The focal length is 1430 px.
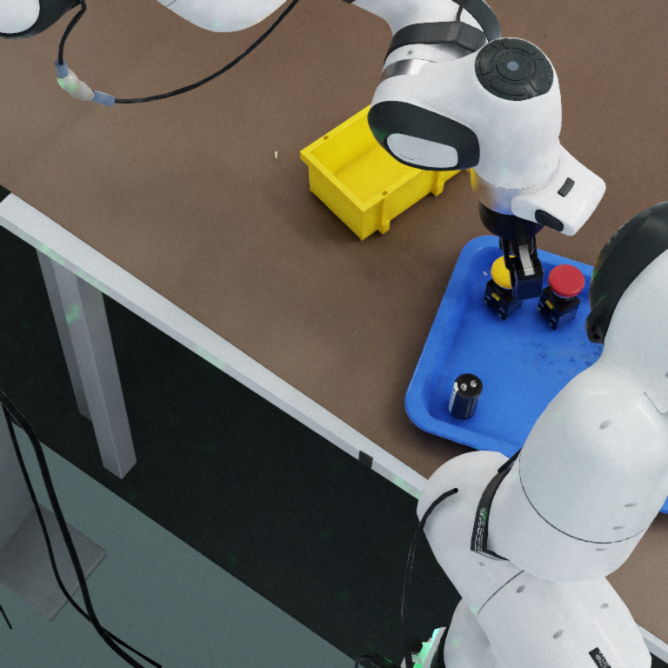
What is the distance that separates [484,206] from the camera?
4.720 ft

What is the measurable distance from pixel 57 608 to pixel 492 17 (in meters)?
1.237

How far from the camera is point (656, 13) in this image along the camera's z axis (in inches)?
73.46

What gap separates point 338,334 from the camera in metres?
1.610

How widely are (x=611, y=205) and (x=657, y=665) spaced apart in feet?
2.757

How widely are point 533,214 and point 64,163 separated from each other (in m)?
0.618

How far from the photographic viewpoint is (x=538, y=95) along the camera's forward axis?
1271 mm

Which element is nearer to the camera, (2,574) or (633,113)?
(633,113)

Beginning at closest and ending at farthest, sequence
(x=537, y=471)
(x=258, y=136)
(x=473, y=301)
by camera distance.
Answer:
(x=537, y=471)
(x=473, y=301)
(x=258, y=136)

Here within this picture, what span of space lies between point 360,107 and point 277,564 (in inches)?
32.22

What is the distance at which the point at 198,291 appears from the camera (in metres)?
1.632

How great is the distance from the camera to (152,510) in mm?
2302

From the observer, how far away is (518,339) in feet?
5.279

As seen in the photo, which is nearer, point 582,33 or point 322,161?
point 322,161

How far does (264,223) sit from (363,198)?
4.76 inches

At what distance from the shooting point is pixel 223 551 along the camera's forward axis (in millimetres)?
2271

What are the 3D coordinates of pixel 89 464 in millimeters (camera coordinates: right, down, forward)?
(-400, 214, 2338)

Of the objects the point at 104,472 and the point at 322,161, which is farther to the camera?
the point at 104,472

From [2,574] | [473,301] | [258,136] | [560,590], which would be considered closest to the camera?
[560,590]

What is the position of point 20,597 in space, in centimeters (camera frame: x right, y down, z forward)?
(-48.3, 40.5, 220.3)

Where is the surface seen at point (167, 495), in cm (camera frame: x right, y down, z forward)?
(-27.0, 26.1, 231.6)

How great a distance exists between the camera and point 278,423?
238.8 centimetres

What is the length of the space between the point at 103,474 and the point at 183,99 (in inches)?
30.96
